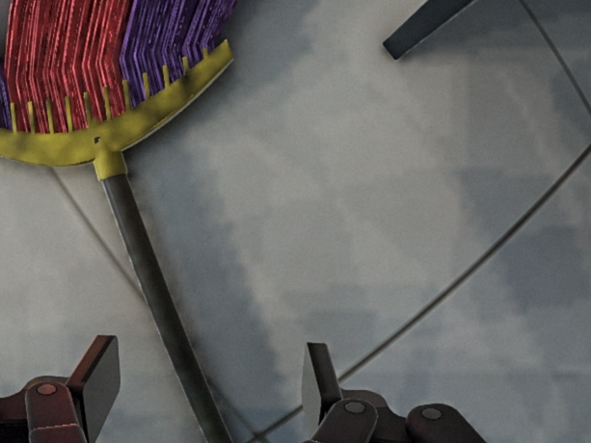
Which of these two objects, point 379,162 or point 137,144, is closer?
point 137,144

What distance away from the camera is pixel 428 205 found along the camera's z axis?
0.36m

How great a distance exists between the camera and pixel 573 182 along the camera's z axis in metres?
0.39

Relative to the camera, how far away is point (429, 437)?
0.331ft

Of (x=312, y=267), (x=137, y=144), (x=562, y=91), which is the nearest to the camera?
(x=137, y=144)

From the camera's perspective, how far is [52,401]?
0.10m

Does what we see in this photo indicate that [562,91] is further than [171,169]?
Yes

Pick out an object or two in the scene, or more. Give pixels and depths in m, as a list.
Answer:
- broom (121,27): 0.292 m

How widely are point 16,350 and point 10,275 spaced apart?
0.06 metres

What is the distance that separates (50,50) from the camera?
0.29 m

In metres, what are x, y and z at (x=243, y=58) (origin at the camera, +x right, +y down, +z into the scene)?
(-0.036, -0.117, 0.331)

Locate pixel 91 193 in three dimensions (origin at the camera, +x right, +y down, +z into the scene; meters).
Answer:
(-0.143, -0.019, 0.316)

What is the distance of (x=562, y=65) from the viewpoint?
0.38 meters

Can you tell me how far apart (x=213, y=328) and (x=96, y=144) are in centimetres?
15.2

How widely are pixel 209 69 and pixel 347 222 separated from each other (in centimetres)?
14.5

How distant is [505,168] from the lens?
0.37 m

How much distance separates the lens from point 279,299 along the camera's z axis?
34.3cm
